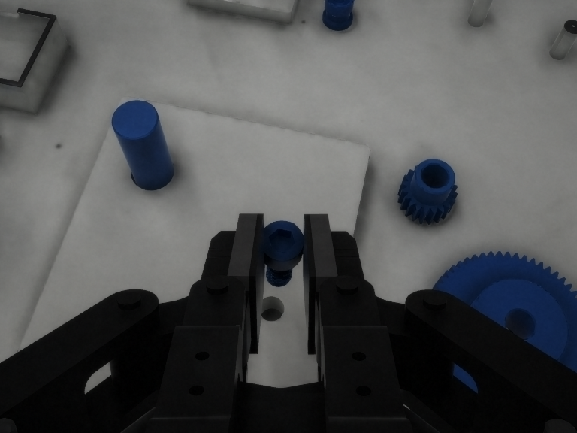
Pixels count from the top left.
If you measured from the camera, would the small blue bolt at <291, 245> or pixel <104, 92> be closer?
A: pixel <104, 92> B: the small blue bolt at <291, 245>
B
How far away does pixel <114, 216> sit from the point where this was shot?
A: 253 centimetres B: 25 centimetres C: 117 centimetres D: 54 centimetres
B
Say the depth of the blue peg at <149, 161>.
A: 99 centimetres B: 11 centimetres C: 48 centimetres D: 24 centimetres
D
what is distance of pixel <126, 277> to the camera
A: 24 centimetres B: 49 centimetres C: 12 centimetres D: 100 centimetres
A
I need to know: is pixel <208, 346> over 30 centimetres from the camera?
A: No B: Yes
A
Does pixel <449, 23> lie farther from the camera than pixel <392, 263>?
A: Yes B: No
A
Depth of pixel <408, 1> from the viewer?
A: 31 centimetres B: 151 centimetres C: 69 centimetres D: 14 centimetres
A
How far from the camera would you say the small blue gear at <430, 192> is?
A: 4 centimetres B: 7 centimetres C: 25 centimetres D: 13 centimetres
C
